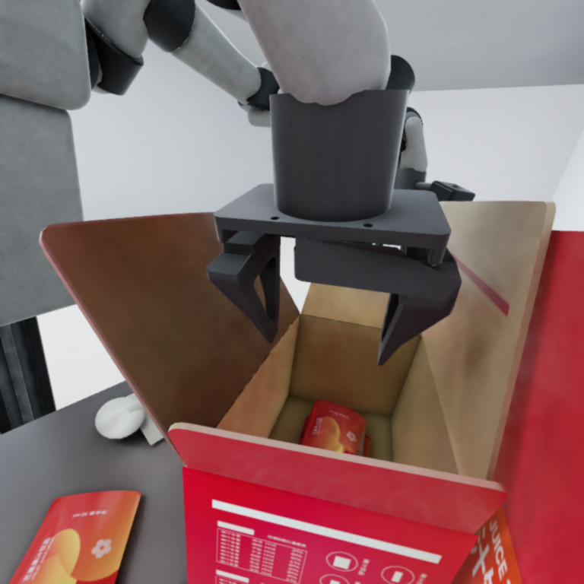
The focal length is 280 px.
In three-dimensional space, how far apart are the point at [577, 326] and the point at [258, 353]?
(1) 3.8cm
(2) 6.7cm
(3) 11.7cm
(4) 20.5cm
(4)

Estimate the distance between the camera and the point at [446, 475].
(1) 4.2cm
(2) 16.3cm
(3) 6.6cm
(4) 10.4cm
(4)

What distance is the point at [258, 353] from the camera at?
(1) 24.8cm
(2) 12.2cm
(1)

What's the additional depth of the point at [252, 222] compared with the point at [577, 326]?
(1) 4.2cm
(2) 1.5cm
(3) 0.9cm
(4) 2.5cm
(1)

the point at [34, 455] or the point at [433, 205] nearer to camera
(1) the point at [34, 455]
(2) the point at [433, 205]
(2)

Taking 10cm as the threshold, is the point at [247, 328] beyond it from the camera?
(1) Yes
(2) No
(1)

